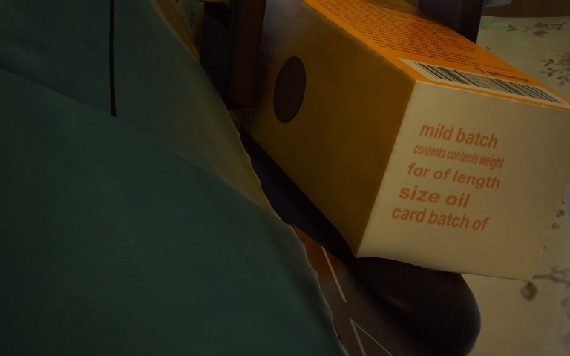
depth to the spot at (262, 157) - 0.32 metres
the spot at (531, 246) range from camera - 0.30 metres
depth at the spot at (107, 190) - 0.21 metres
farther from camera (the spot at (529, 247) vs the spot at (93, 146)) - the spot at (529, 247)
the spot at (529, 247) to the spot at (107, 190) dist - 0.12 metres
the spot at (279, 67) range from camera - 0.32 metres
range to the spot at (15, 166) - 0.21 metres
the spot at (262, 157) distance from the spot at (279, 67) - 0.02 metres
